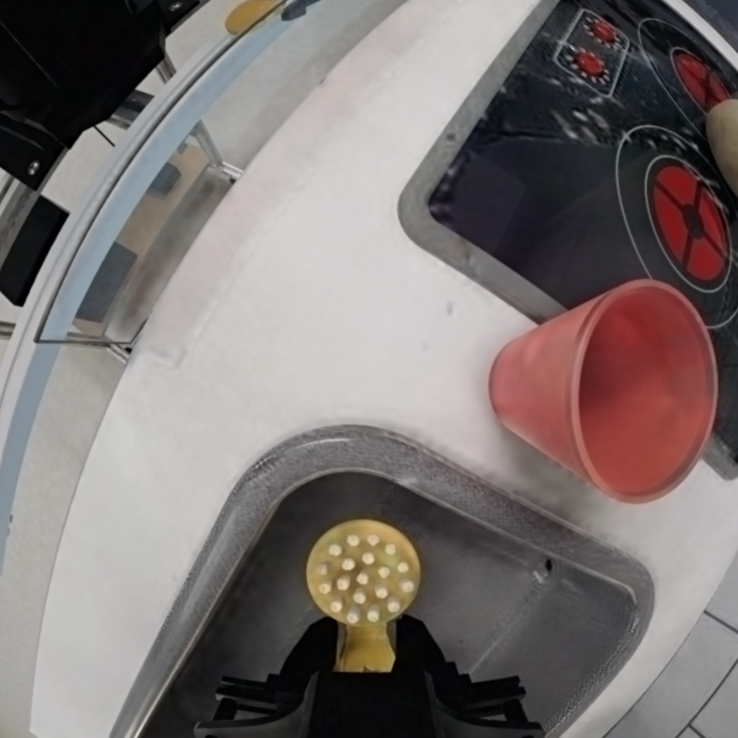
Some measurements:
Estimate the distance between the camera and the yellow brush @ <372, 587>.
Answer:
approximately 0.122 m
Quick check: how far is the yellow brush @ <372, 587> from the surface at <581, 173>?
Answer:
approximately 0.161 m
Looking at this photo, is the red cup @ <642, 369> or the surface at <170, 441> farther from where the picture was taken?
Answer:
the surface at <170, 441>
